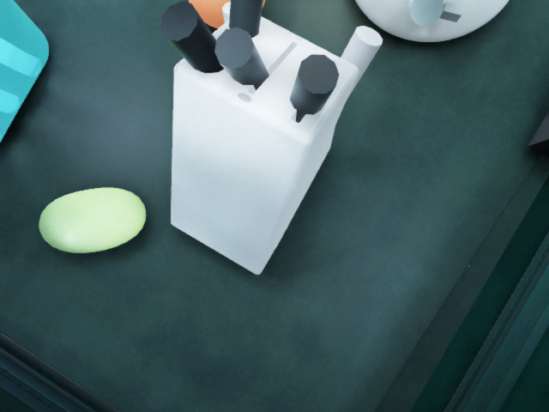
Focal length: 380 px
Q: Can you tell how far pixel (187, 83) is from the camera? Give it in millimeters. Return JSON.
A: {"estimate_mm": 161}
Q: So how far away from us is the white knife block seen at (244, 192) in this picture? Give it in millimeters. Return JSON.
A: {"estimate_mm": 200}
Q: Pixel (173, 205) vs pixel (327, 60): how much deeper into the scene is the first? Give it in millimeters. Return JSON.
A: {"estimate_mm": 108}
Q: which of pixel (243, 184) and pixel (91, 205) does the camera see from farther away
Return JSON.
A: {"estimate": "pixel (91, 205)"}
